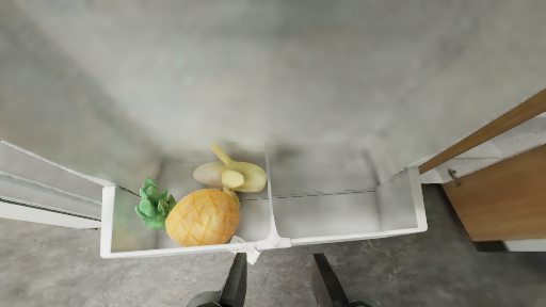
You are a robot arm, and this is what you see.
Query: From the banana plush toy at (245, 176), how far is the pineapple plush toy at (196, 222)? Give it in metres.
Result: Roughly 0.097 metres.
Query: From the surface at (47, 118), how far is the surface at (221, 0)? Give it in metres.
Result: Roughly 0.203 metres.
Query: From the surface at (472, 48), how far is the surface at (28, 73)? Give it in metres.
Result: Roughly 0.423 metres.
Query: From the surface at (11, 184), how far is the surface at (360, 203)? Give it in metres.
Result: Roughly 0.969 metres.
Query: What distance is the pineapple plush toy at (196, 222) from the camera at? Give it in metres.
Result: Close to 0.208 metres.
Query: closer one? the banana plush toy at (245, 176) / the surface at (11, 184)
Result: The banana plush toy at (245, 176) is closer.
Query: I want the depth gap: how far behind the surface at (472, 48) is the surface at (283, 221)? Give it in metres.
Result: The surface at (283, 221) is farther by 0.120 metres.
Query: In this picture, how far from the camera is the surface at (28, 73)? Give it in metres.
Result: Its depth is about 0.150 metres.
